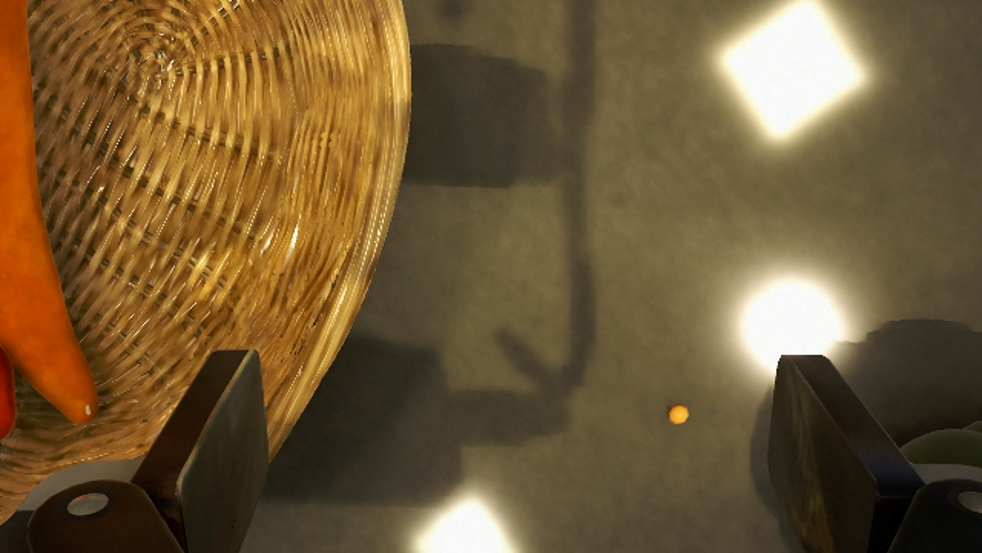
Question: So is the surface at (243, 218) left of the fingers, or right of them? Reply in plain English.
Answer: In the photo, the surface at (243, 218) is found to the left of the gripper.

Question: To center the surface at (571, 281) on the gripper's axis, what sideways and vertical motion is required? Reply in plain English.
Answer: To center the surface at (571, 281) on the tool axis, the gripper moves 0.7 inches right and 1.0 inches down.

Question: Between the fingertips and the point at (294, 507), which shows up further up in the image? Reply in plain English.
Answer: In the image, the fingertips appear further up.

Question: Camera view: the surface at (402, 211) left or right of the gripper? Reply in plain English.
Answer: The side of the gripper that the surface at (402, 211) is on is the left.

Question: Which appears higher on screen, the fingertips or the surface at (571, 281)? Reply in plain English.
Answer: In the shot, the surface at (571, 281) appears higher than the fingertips.

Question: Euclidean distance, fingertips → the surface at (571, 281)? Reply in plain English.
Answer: The separation between the fingertips and the surface at (571, 281) measures 4.7 inches.

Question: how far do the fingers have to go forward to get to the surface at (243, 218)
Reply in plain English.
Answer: The fingertips would come level with the surface at (243, 218) after a forward move of 4.5 inches.

